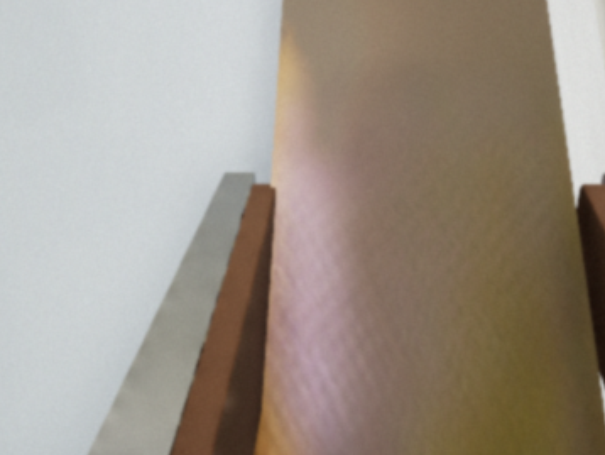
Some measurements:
depth reading for the surface at (480, 14) (cm)	9.4
measured distance the surface at (73, 34) to the surface at (452, 83) (cm)	7.4
estimated depth of the surface at (580, 357) (cm)	7.6
distance camera to the surface at (149, 109) (cm)	12.3
